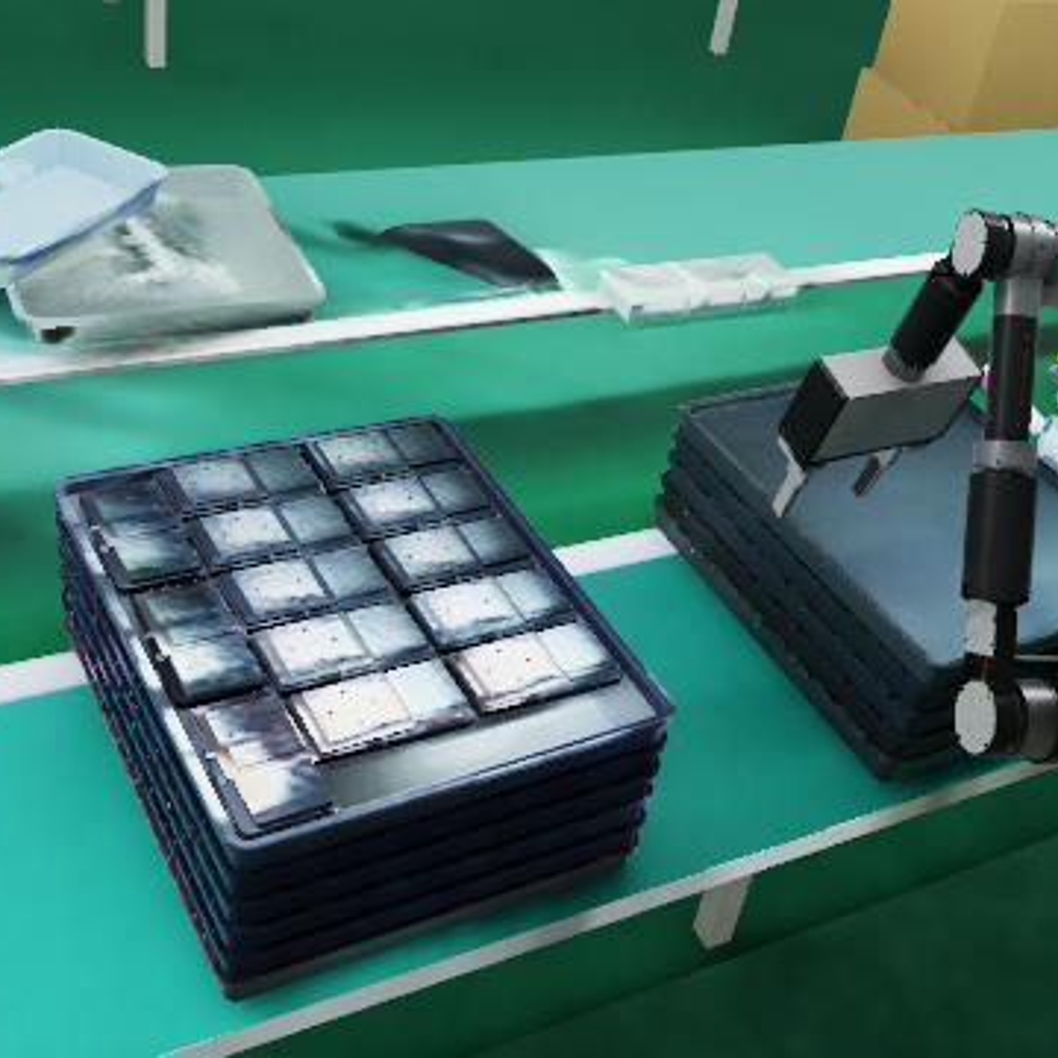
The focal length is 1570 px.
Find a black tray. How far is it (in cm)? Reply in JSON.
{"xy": [686, 483], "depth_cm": 156.7}
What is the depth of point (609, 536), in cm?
161.3
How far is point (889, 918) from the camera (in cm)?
228.5
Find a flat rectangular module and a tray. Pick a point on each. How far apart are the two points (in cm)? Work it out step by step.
Flat rectangular module: at (362, 583), depth ~ 120.4 cm
Tray: at (559, 736), depth ~ 113.5 cm
Difference across the image ~ 19.0 cm
Depth difference = 120.4 - 113.5 = 6.9 cm
Straight-line distance = sqrt(difference across the image**2 + depth difference**2) = sqrt(19.0**2 + 6.9**2) = 20.2 cm
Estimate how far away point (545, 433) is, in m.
1.74
